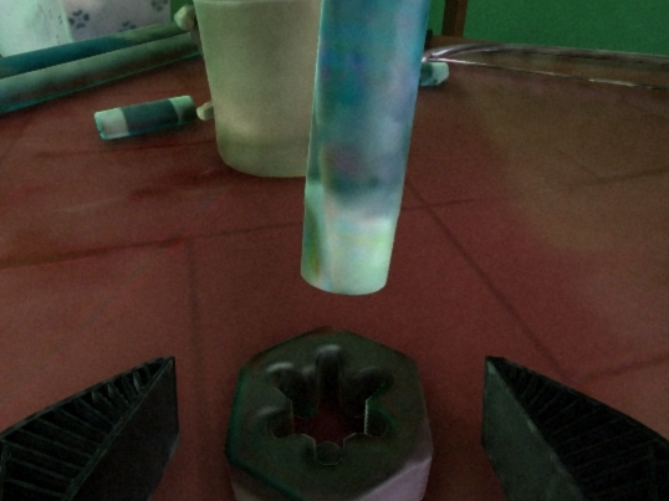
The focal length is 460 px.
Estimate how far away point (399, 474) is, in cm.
11.2
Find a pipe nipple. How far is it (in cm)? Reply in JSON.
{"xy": [347, 87], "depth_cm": 8.6}
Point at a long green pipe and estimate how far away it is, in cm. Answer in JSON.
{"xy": [15, 92], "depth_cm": 37.8}
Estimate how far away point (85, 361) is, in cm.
16.8
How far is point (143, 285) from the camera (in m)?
0.20
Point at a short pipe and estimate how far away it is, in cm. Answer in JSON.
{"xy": [187, 108], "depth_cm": 35.3}
